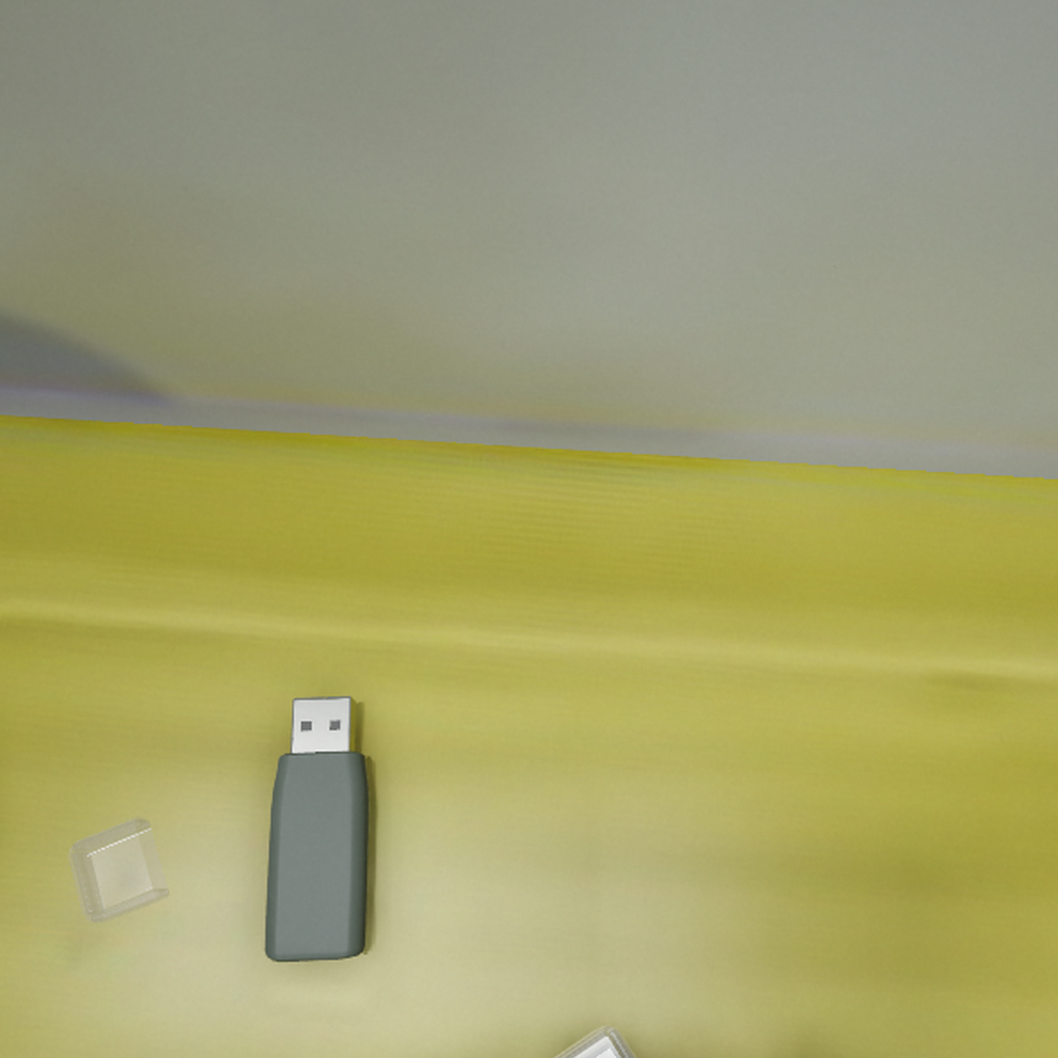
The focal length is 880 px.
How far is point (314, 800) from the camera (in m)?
0.171
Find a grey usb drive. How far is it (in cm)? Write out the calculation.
Location: (310, 896)
Endpoints: (314, 959), (323, 696)
Span in pixels = sqrt((323 - 314)^2 + (959 - 696)^2) = 263 px
True span ≈ 5.0 cm
Distance = focal length * true span / span in pixels = 880 * 5.0 / 263 = 16.7 cm
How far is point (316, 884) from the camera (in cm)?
16.7
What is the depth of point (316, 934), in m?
0.165
